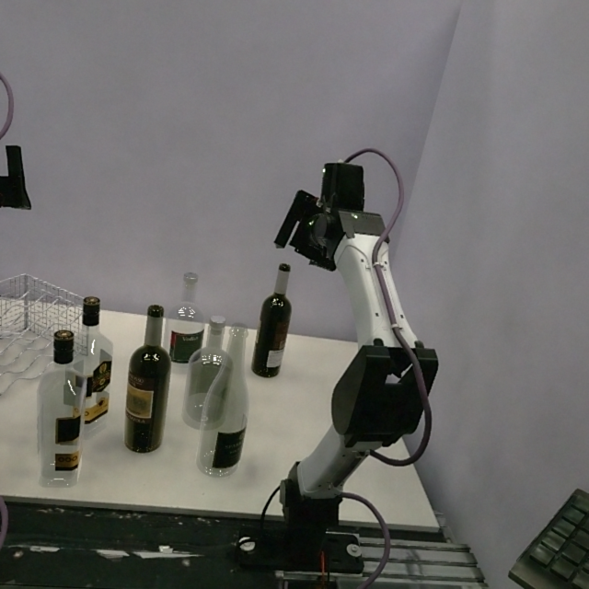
Need the farther of point (329, 179) and the open clear bottle at (215, 444) from the camera.
the open clear bottle at (215, 444)
As seen in the photo, which lies farther from the camera: point (533, 441) or the green wine bottle at (264, 367)?
the green wine bottle at (264, 367)
From the camera, how far is the clear square bottle at (66, 425)?
859 mm
In this picture, how far from the camera is the wire wine rack at (26, 292)?
1309 mm
What distance separates point (382, 314) from the camera?
639 mm
Compared with point (139, 409), is point (176, 19) closer to the camera? Write 1 for yes and 0 for no.
0
